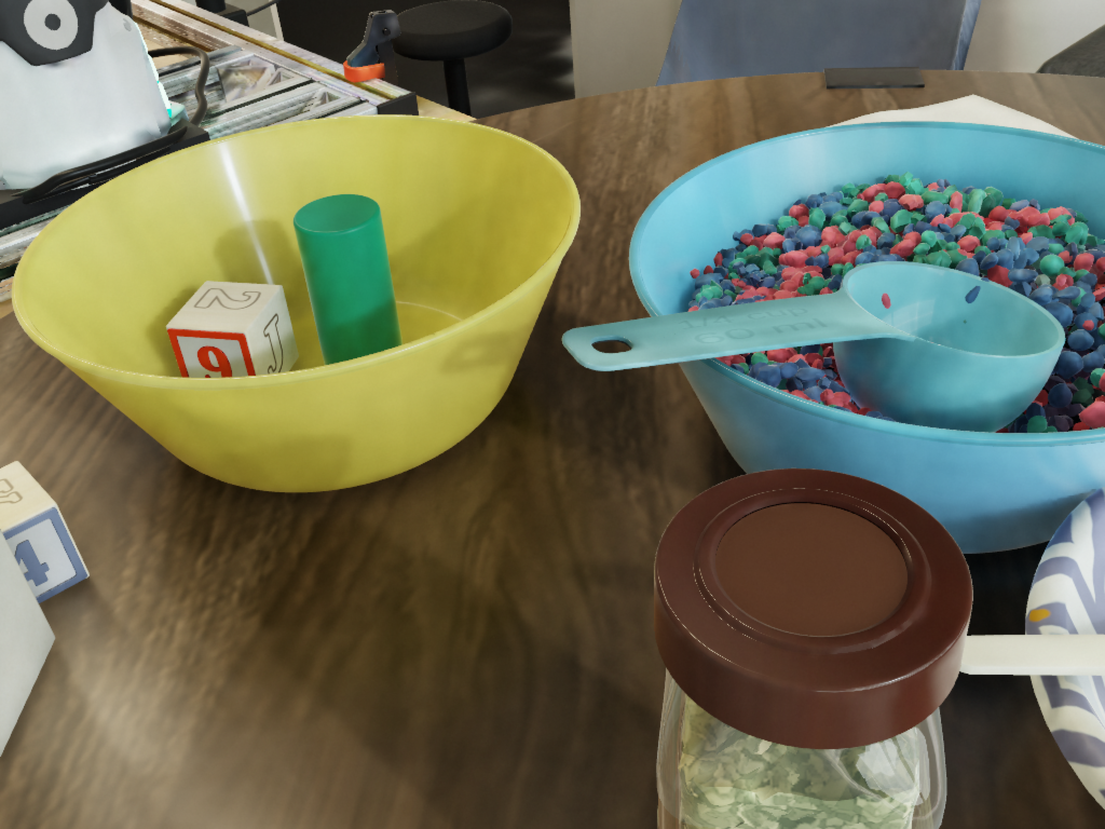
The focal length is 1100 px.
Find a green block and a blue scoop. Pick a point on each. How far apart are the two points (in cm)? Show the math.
Green block: at (349, 220), depth ≈ 35.0 cm
Blue scoop: at (924, 347), depth ≈ 27.8 cm
Gap in the image plane ≈ 16.5 cm
Depth gap = 35.0 − 27.8 = 7.2 cm
Total distance = √(gap in the image plane² + depth gap²) = √(16.5² + 7.2²) = 18.0 cm
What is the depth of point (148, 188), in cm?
39.3
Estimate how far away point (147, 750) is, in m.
0.270
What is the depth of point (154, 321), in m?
0.388
